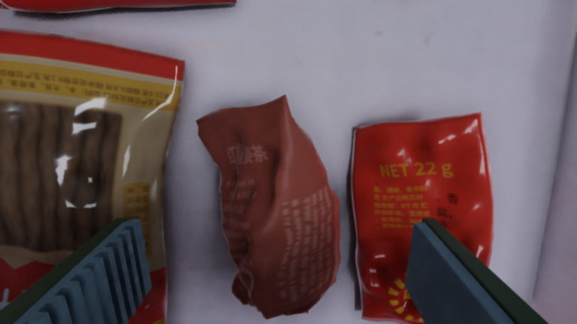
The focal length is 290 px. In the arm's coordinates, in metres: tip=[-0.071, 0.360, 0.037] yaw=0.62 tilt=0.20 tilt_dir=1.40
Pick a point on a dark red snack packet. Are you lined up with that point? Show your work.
Dark red snack packet: at (272, 163)
Where the gripper would land: (274, 247)
Error right in the picture ≈ 0.000 m
Error up in the picture ≈ 0.026 m
Picture right, in the arm's axes = (cos(yaw), sin(yaw)) = (cos(0.62), sin(0.62)) = (0.814, 0.581)
Picture up, in the arm's axes = (-sin(yaw), cos(yaw)) = (-0.581, 0.814)
Move = error right × picture right + error up × picture up = 0.000 × (0.814, 0.581) + 0.026 × (-0.581, 0.814) = (-0.015, 0.021) m
Target = tip + move = (-0.071, 0.360) + (-0.015, 0.021) = (-0.086, 0.381) m
Distance to move = √((-0.015)² + 0.021²) = 0.026 m
Lined up (within 0.02 m)? 0.026 ≥ 0.02, so no
